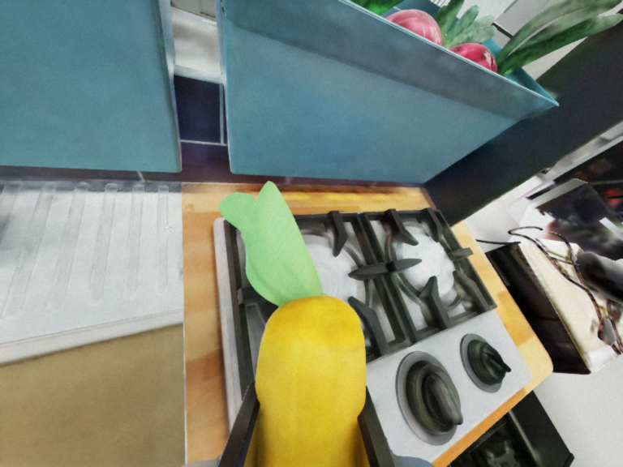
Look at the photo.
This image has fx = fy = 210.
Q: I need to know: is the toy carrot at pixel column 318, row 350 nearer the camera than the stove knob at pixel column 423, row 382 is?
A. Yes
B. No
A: A
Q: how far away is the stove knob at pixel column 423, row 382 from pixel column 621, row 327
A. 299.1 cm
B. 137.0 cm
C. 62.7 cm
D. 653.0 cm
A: C
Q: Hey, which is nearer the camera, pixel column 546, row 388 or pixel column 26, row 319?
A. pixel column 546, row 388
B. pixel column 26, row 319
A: B
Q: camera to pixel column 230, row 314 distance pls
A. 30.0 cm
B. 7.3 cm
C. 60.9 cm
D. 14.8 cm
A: D
